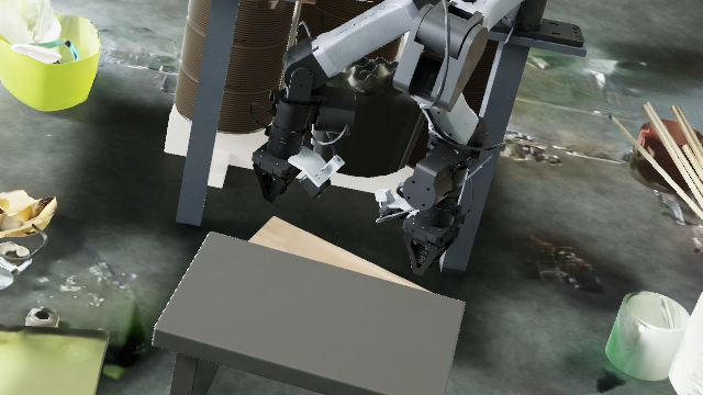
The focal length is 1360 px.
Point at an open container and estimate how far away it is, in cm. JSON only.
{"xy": [645, 353], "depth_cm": 216.8}
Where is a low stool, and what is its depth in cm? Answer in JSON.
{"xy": [356, 341], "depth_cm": 179.7}
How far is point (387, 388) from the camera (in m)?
1.723
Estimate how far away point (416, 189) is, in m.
2.064
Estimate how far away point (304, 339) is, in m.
1.778
